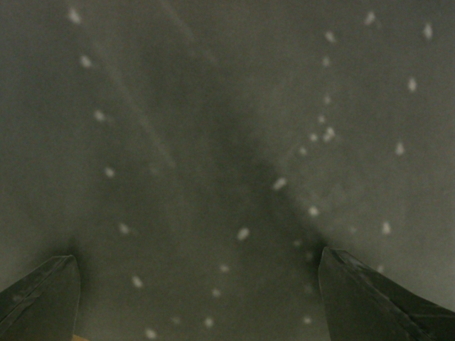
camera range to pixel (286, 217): 15 cm.
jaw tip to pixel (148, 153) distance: 3 cm.
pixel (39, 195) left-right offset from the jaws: Left: 4 cm.
